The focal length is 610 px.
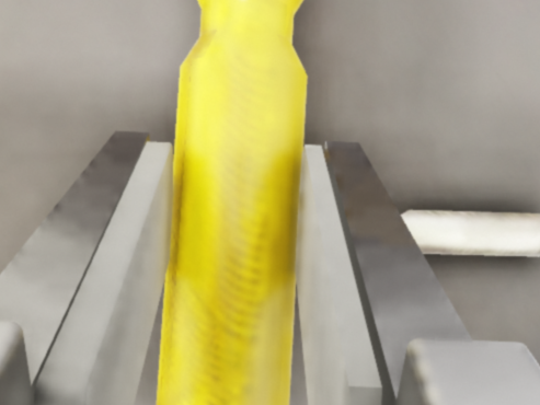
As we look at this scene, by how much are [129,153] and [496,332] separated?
0.249ft

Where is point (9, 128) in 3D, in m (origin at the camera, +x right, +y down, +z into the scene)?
(-0.047, -0.013, 0.110)

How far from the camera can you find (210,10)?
76mm

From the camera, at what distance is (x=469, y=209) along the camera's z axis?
0.110 metres

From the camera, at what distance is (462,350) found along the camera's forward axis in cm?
3.4

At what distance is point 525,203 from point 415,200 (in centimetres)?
1.9

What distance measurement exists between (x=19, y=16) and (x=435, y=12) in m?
0.075

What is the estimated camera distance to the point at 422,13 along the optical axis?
4.33 inches

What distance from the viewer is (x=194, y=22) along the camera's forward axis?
0.361 feet

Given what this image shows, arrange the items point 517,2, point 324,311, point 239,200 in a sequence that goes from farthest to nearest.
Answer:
point 517,2
point 239,200
point 324,311

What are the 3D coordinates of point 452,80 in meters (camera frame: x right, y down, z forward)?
(0.033, -0.022, 0.110)

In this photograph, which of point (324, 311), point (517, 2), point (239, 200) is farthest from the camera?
point (517, 2)

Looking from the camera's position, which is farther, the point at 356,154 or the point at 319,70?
the point at 319,70

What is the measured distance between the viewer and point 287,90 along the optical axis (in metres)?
0.074

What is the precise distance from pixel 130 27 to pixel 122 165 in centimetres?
5.4

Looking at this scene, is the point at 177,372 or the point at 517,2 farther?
the point at 517,2

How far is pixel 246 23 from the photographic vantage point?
74 millimetres

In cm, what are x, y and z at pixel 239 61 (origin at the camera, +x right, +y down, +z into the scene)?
(-0.4, -1.6, 7.2)

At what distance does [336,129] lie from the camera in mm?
110

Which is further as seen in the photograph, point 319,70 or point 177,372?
point 319,70

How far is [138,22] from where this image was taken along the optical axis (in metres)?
0.110

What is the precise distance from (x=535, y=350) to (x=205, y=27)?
0.265 ft
